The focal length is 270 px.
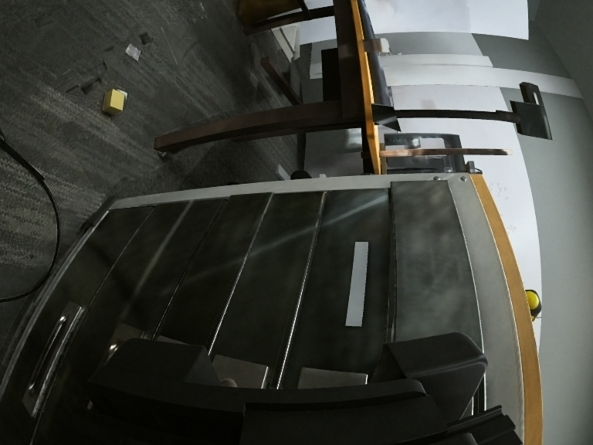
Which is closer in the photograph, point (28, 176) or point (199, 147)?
point (28, 176)

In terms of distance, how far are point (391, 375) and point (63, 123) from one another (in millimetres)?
834

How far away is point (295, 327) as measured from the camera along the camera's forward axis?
0.724ft

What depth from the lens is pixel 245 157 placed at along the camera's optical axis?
146.6cm

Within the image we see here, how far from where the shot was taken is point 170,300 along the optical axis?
27.1 centimetres

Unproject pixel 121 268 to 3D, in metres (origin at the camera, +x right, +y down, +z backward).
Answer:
(-0.257, 0.067, -0.334)

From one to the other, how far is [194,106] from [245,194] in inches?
34.68

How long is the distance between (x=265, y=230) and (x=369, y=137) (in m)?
0.388

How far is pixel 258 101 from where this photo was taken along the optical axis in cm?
161.0

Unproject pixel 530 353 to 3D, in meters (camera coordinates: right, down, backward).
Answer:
(0.187, 0.105, -0.139)

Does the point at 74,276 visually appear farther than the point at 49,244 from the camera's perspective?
No

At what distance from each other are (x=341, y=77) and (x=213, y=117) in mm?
761

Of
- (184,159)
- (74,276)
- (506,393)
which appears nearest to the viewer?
(506,393)

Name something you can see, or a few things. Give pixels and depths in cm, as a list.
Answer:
- yellow block (117,100): 62.4 cm
- drawer (249,340): 21.6 cm

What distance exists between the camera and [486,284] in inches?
7.66

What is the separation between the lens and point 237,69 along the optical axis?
4.421 ft

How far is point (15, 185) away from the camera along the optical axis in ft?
1.244

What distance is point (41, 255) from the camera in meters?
0.449
